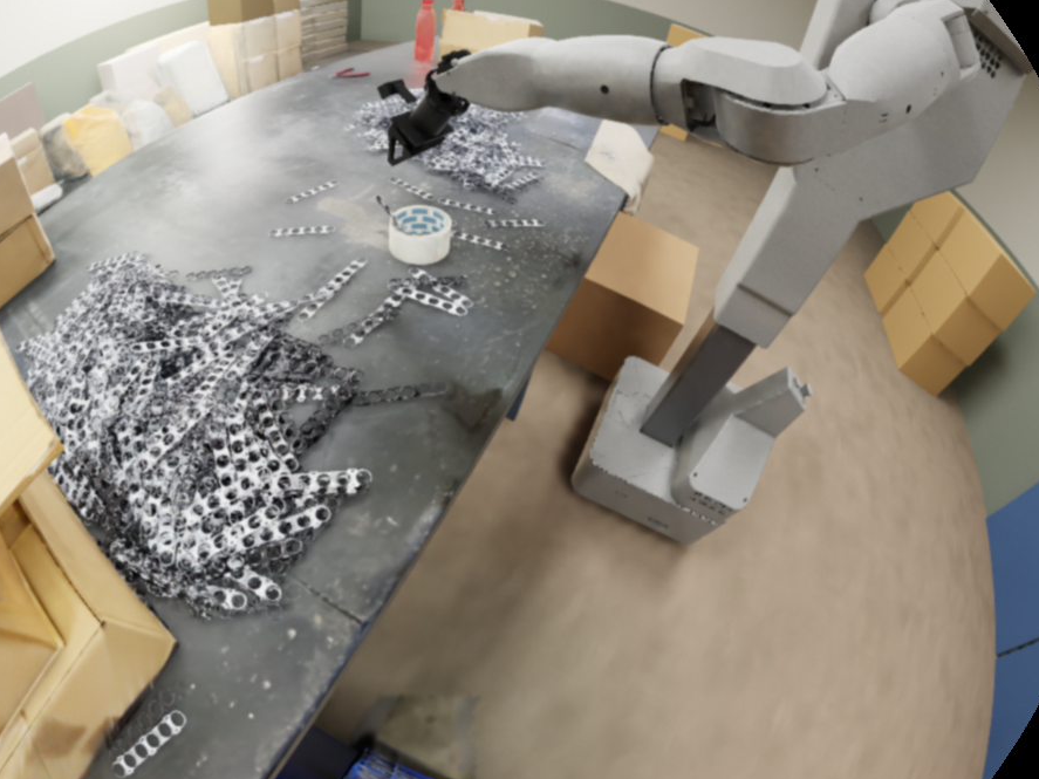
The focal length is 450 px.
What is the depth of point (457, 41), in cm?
119.8
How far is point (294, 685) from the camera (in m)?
0.319
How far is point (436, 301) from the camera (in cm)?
61.2
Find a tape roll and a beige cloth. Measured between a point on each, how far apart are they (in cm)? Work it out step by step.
Tape roll: pixel (429, 245), depth ≈ 63.0 cm
Beige cloth: pixel (635, 163), depth ≈ 100.4 cm
Offset in the image plane ≈ 61.8 cm
Depth offset = 100.4 - 63.0 = 37.4 cm
Total distance = √(offset in the image plane² + depth offset²) = √(61.8² + 37.4²) = 72.2 cm
